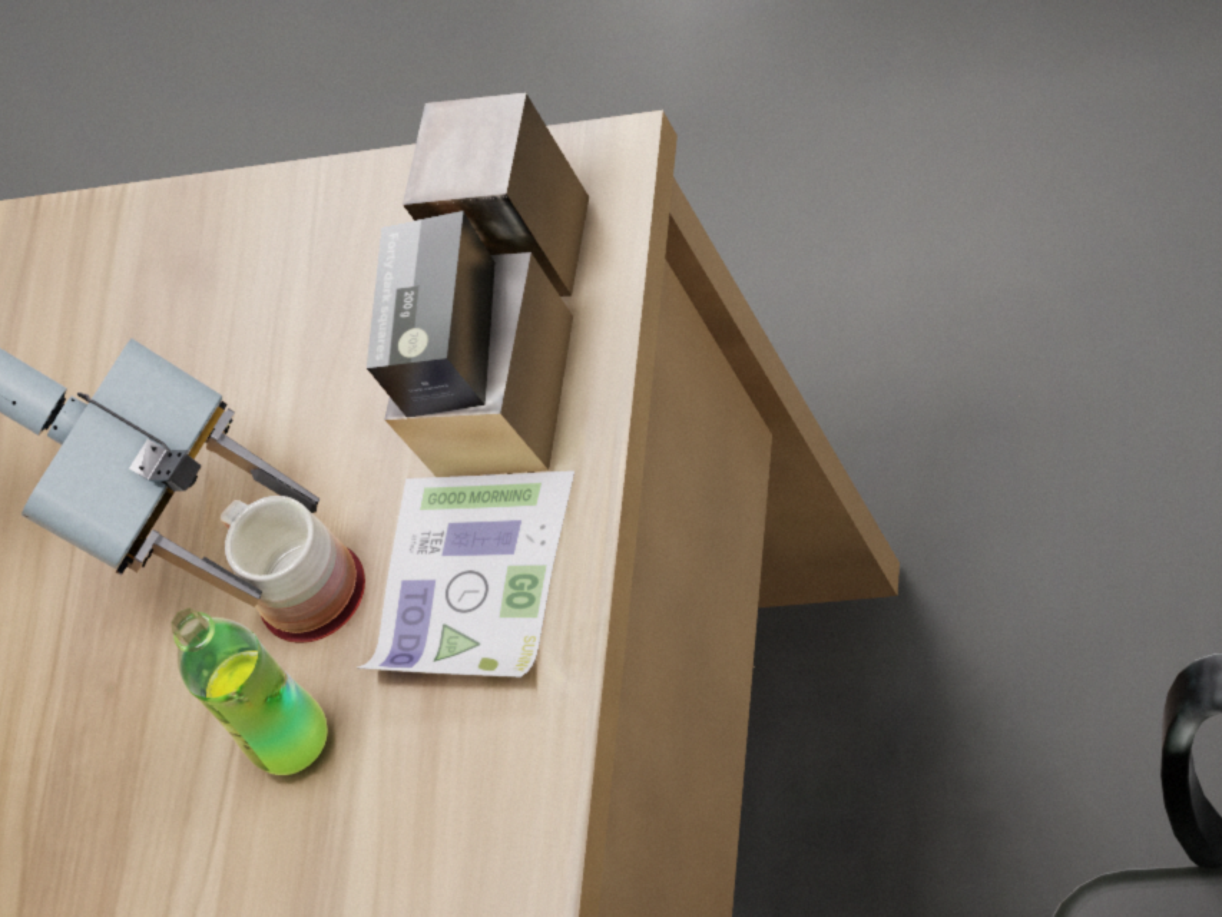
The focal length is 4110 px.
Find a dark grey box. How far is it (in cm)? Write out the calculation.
Pixel: (430, 323)
Edge pixels: (423, 415), (437, 216)
Size in the image = √((437 − 423)² + (415 − 216)²) = 199 px
Physical size ≈ 15.1 cm
Depth = focal length × physical size ÷ size in the image = 4110 × 15.1 ÷ 199 = 311.9 cm
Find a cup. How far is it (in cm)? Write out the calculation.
Pixel: (294, 558)
Edge pixels: (227, 505), (336, 614)
Size in the image = √((336 − 227)² + (614 − 505)²) = 154 px
Physical size ≈ 11.8 cm
Depth = focal length × physical size ÷ size in the image = 4110 × 11.8 ÷ 154 = 314.9 cm
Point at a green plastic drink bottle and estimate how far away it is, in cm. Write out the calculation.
Pixel: (255, 682)
Edge pixels: (213, 716), (274, 660)
Size in the image = √((274 − 213)² + (716 − 660)²) = 83 px
Physical size ≈ 6.1 cm
Depth = focal length × physical size ÷ size in the image = 4110 × 6.1 ÷ 83 = 302.1 cm
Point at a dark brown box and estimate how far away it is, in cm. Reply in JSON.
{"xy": [516, 351], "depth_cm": 311.3}
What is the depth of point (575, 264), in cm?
324.3
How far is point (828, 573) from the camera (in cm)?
384.6
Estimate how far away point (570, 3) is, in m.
4.387
